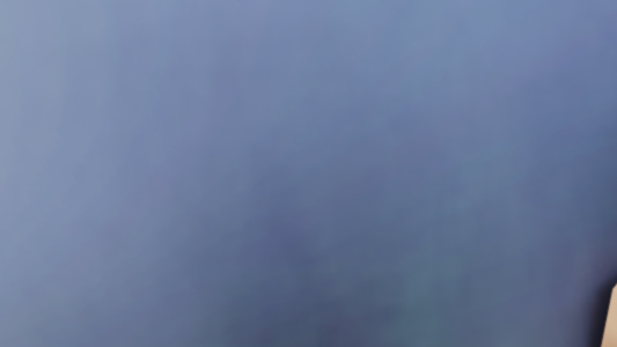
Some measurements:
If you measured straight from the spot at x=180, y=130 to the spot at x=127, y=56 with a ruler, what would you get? Close to 0.8cm.
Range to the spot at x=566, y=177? Close to 8.0cm.
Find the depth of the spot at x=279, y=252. The camera is 8.4cm from the spot at x=279, y=252.
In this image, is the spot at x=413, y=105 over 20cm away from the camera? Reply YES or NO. NO
